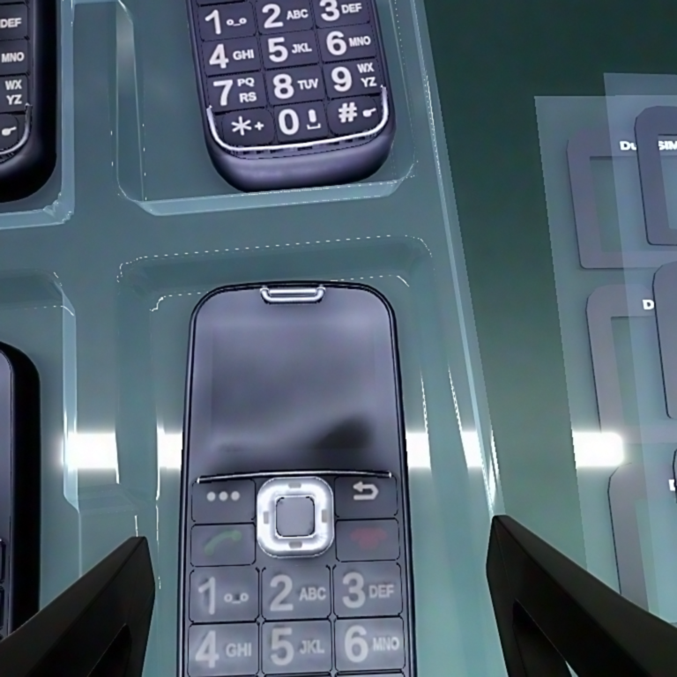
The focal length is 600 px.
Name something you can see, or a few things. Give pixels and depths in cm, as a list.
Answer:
- phone (338, 574): 13.4 cm

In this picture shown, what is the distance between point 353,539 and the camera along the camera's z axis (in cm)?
13.6

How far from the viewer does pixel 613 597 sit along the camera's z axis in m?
0.077

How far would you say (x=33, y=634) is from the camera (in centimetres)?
7.5

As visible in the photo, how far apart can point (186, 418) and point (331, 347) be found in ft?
0.126

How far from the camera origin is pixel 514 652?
0.098 m

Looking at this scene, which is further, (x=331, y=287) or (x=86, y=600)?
(x=331, y=287)

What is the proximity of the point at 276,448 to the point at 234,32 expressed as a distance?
0.371ft

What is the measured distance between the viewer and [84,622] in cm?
8.1

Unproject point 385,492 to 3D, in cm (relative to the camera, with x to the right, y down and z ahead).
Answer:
(1.1, 3.6, 13.8)

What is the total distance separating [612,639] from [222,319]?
107mm

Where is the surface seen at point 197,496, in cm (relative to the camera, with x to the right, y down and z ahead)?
(-3.2, 3.6, 13.7)

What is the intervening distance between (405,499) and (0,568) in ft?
0.300

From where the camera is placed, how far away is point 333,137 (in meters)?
0.159

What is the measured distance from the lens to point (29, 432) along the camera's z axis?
0.144 m

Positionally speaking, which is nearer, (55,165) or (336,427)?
(336,427)

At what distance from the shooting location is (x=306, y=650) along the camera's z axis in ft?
0.427
